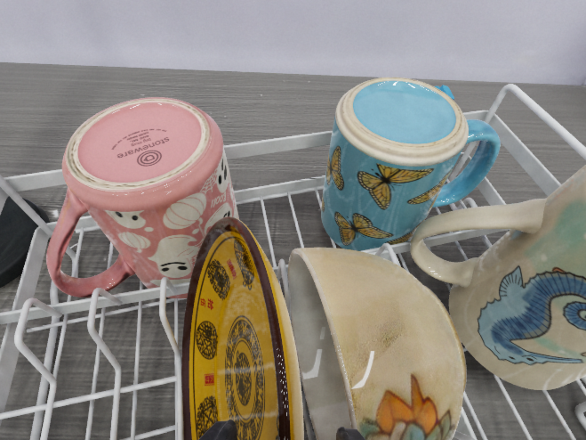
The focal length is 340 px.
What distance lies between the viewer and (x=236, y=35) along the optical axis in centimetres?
51.3

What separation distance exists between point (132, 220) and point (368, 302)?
0.12 meters

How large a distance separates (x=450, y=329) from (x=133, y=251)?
0.572 feet

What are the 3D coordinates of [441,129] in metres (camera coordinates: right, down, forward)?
(0.091, -0.056, 0.205)

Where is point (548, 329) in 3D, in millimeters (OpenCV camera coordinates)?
(133, 57, 176)

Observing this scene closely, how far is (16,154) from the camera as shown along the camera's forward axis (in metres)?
0.41

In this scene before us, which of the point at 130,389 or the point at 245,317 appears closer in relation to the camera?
the point at 245,317

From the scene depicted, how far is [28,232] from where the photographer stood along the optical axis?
1.068 ft

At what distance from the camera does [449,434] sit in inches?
5.13

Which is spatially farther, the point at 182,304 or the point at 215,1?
the point at 215,1

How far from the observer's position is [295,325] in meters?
0.22

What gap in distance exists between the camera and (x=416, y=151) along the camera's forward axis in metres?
0.19

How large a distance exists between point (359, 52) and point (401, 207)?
401 millimetres

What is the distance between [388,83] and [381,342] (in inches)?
7.00

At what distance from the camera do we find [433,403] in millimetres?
122

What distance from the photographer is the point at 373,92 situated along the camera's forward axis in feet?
0.74
